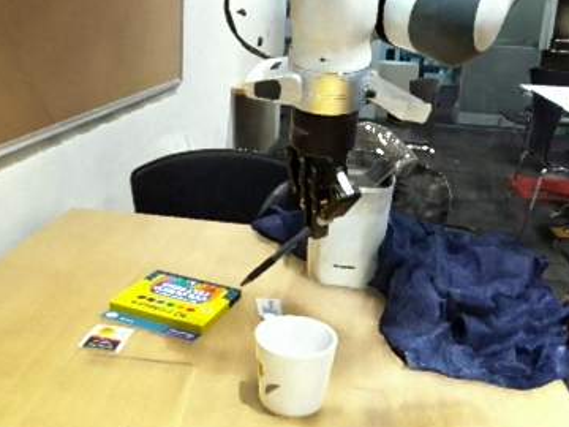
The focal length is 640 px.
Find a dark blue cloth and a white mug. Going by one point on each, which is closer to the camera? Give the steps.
Dark blue cloth: at (454, 293), depth ≈ 87.9 cm
White mug: at (302, 385), depth ≈ 72.2 cm
Depths: 72.2 < 87.9
Closer to the camera: white mug
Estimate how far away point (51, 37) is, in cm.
133.4
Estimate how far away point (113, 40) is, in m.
1.665
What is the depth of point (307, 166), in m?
0.748
